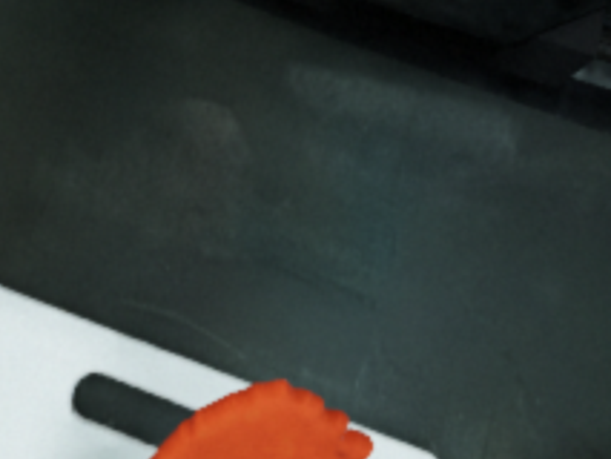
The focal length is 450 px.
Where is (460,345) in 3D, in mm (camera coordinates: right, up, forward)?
(70, -62, 255)

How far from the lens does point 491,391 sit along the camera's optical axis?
0.251m

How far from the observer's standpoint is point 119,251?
22.2cm

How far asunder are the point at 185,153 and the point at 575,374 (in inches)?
9.30

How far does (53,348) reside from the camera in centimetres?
19.5

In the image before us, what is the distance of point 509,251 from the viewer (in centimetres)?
27.9

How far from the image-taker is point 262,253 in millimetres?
242

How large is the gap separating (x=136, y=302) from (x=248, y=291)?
0.059 m

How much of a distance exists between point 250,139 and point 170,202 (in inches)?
2.40

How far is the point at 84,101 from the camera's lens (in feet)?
0.795

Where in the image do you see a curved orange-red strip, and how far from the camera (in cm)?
(276,457), 8.7 cm

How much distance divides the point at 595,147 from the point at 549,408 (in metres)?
0.156

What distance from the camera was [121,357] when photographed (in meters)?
0.203

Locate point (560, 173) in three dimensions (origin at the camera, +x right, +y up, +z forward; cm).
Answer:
(13.6, 3.1, 30.3)

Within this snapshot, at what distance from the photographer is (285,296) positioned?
23.8 centimetres
